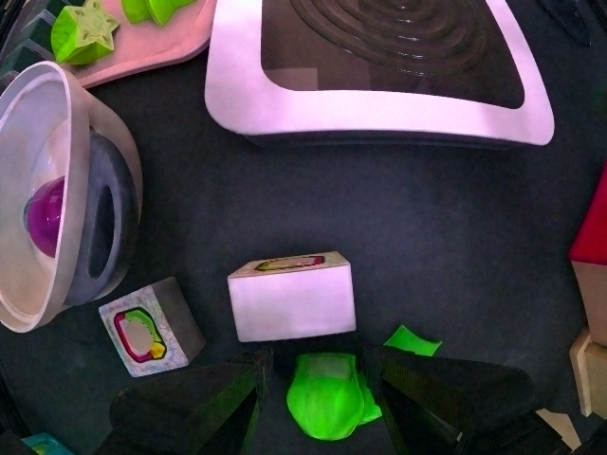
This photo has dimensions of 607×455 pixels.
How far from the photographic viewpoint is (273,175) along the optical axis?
111 mm

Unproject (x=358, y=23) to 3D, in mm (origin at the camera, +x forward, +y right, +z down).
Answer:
(76, 21, -77)

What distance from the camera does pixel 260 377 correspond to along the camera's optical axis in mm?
84

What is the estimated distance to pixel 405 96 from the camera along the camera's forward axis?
76 mm

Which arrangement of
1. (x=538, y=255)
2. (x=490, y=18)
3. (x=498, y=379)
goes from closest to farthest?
1. (x=498, y=379)
2. (x=490, y=18)
3. (x=538, y=255)

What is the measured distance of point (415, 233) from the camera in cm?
11.1

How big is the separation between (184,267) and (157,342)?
0.121 feet

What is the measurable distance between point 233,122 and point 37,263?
152 millimetres

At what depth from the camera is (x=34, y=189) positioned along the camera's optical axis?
10.4 centimetres

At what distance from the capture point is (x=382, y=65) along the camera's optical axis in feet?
0.250

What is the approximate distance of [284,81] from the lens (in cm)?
7.6

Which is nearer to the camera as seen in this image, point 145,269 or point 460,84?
point 460,84

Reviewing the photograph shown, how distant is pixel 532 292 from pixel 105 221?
20.8 cm

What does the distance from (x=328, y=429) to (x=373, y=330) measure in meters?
0.060

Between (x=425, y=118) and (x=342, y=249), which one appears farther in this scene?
(x=342, y=249)

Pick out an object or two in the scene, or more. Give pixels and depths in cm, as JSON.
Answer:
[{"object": "husk leaf", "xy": [335, 406], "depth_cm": 10.9}, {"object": "small white block", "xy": [295, 309], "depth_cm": 7.4}]

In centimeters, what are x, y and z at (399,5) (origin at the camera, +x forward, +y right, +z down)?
(7.6, 4.0, -9.2)

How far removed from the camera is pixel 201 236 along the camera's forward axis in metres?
0.112
